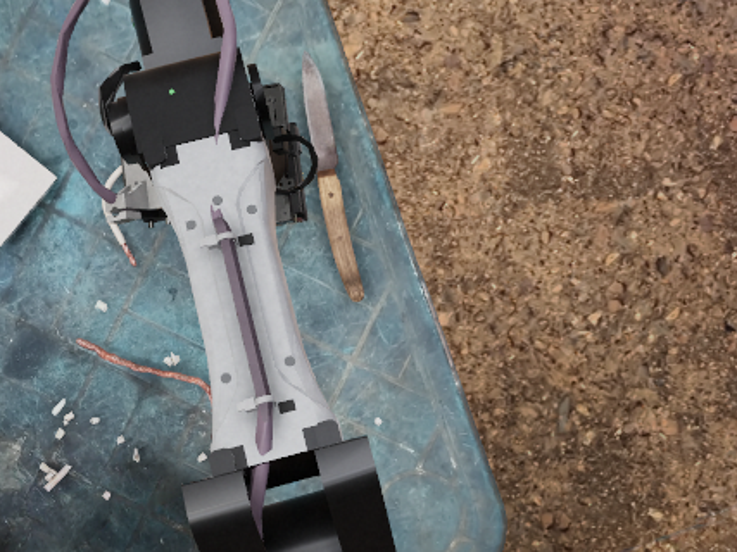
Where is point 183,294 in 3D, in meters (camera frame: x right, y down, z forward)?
(-0.150, 0.015, 0.946)

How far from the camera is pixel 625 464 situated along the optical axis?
5.527 feet

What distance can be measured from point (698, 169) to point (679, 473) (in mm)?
453

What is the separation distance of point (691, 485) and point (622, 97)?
0.58 meters

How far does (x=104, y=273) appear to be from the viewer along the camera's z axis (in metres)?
0.95

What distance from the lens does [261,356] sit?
1.848ft

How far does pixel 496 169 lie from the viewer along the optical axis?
172.5 cm

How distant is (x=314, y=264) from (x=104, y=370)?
0.19 m

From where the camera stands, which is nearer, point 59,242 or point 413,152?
point 59,242

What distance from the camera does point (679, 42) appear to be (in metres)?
1.76

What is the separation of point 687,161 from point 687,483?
47.9 cm

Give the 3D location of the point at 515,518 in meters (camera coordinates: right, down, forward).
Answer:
(0.211, 0.349, 1.671)

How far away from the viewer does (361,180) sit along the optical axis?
958mm

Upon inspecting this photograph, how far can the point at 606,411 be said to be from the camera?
169.7 cm

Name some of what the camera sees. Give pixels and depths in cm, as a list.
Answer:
- knife [328, 192]: 94.4 cm
- bare twisted copper wire [197, 382]: 93.5 cm

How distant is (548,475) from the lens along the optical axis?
5.518ft

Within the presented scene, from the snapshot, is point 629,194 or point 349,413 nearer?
point 349,413
